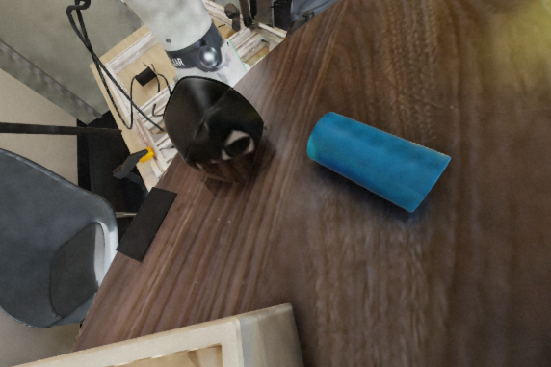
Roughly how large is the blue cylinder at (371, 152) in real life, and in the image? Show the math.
Real span ~ 5.9 cm
Opposite edges: (316, 123), (432, 185)
Span in the image = sqrt((432 - 316)**2 + (185 - 123)**2) = 132 px
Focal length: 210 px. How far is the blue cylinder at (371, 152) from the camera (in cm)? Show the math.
Depth = focal length * real span / span in the image = 210 * 5.9 / 132 = 9.4 cm
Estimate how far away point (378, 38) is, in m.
0.170
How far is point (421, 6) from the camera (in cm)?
17.2
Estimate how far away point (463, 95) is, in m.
0.127
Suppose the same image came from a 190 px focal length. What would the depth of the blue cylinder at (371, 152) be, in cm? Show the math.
Depth = focal length * real span / span in the image = 190 * 5.9 / 132 = 8.5 cm
